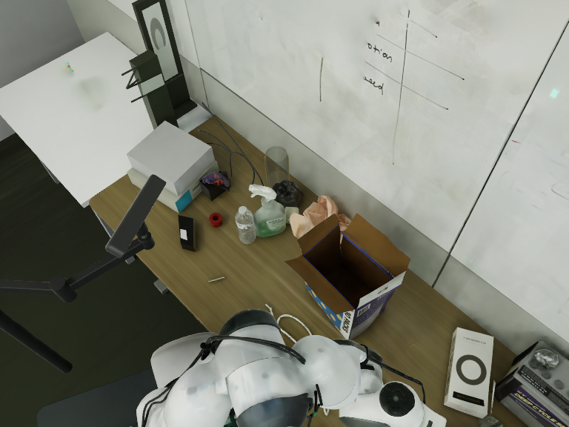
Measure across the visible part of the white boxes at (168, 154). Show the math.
True span ≈ 25.9 cm
Opposite edges: (143, 139), (199, 174)
Span in the image = sqrt((199 - 143)^2 + (174 - 139)^2) = 66 px
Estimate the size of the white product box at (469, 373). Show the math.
True span ≈ 24.1 cm
Opposite edges: (465, 412), (475, 332)
Span in the image = sqrt((475 - 465)^2 + (412 - 332)^2) = 81 px
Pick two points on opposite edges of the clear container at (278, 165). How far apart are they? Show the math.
True span ≈ 8.9 cm
Opposite edges: (265, 166), (288, 165)
Span in the image = sqrt((288 - 265)^2 + (166 - 165)^2) = 23 px
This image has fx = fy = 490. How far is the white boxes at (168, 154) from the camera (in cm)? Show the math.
Depth = focal length * true span / span in the image = 490 * 25.9 / 66 = 192.3 cm
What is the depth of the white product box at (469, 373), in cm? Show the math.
Depth = focal length * true span / span in the image = 490 * 24.1 / 81 = 145.8 cm
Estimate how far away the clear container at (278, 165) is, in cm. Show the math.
Depth = focal length * true span / span in the image = 490 * 8.9 / 23 = 189.6 cm
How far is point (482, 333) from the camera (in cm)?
151.7
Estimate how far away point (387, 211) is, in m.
1.60
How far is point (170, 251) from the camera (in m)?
1.78
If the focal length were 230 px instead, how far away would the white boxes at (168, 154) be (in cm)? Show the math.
Depth = focal length * true span / span in the image = 230 * 25.9 / 66 = 90.3 cm
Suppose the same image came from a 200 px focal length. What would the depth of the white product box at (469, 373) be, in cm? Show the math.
Depth = focal length * true span / span in the image = 200 * 24.1 / 81 = 59.5 cm
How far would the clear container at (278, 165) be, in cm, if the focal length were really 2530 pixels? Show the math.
Depth = focal length * true span / span in the image = 2530 * 8.9 / 23 = 979.0 cm
